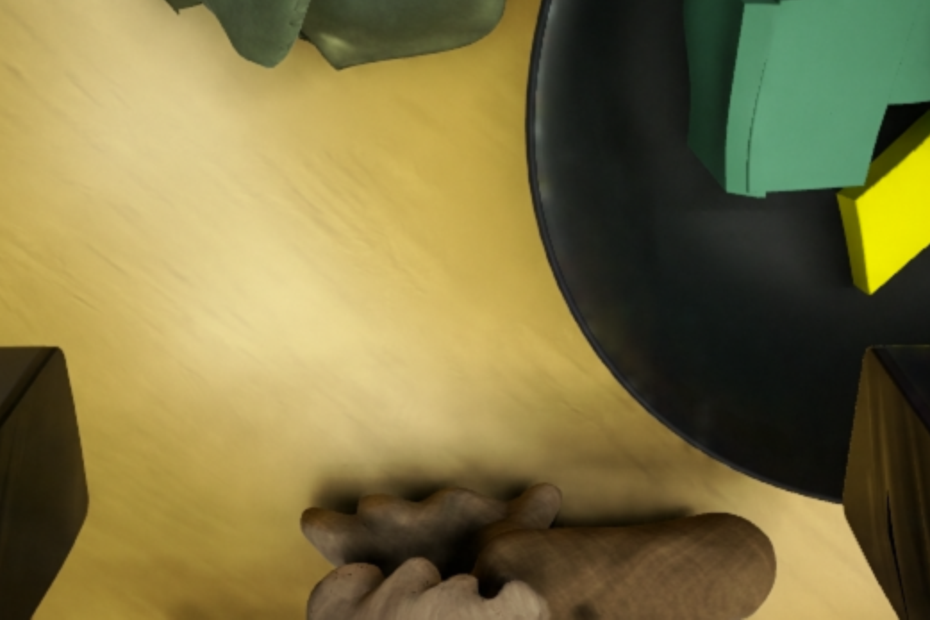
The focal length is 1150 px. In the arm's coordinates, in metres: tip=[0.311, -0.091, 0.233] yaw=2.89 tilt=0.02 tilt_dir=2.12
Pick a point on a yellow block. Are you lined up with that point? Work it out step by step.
Yellow block: at (884, 215)
Going straight down, the gripper lands at: (463, 74)
Offset right in the picture ≈ 0.096 m
Offset up in the picture ≈ -0.027 m
Picture right, in the arm's axes = (cos(yaw), sin(yaw)) = (cos(2.89), sin(2.89)) = (-0.969, 0.249)
Picture up, in the arm's axes = (-sin(yaw), cos(yaw)) = (-0.249, -0.969)
Move = offset right × picture right + offset up × picture up = 0.096 × (-0.969, 0.249) + (-0.027) × (-0.249, -0.969) = (-0.086, 0.050) m
Goal = tip + move = (0.311, -0.091) + (-0.086, 0.050) = (0.225, -0.041) m
Length of the move = √((-0.086)² + 0.050²) = 0.099 m
Lined up (within 0.02 m)? 0.099 ≥ 0.02, so no
